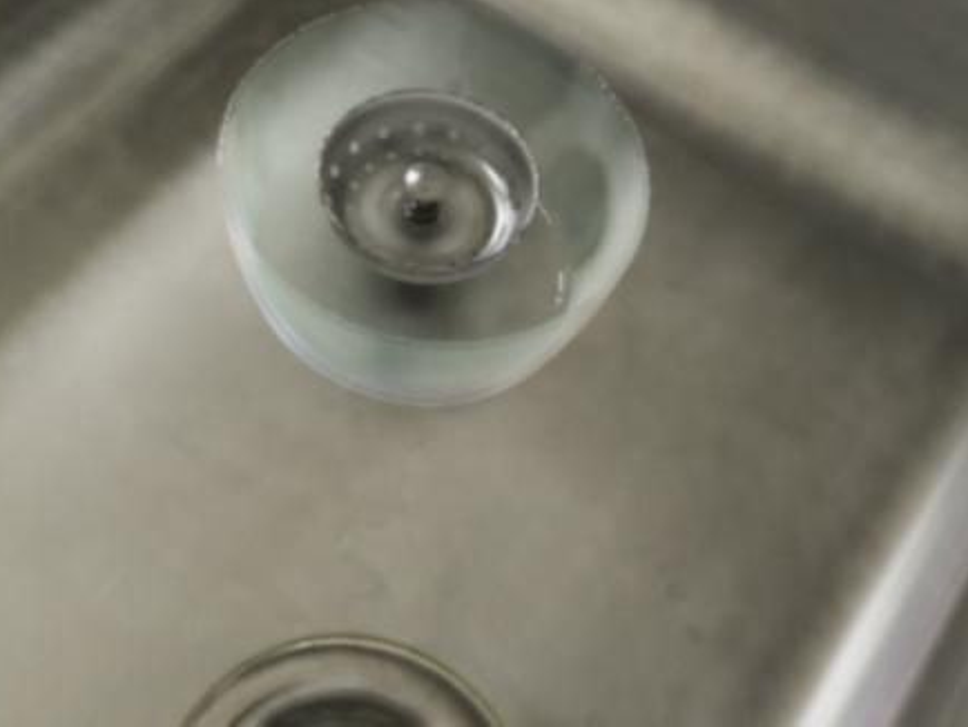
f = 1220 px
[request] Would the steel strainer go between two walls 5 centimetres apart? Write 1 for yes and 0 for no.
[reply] 0
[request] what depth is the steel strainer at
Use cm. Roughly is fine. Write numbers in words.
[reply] Forty-six centimetres.
